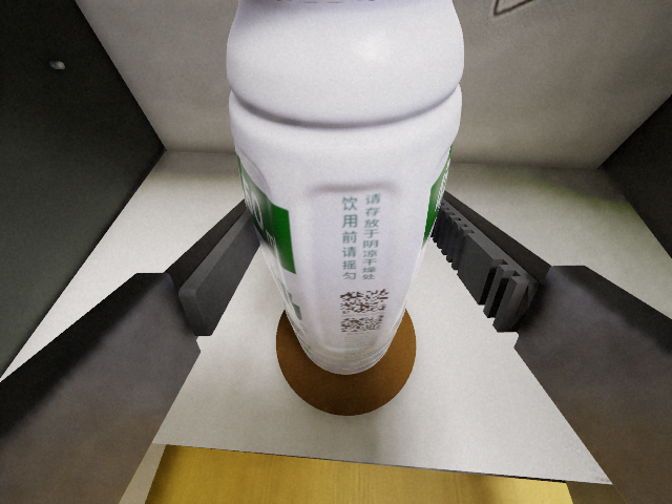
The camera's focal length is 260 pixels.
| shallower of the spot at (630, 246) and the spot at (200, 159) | the spot at (630, 246) |
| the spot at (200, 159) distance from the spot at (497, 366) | 0.345 m |
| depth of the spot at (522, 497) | 0.368 m |
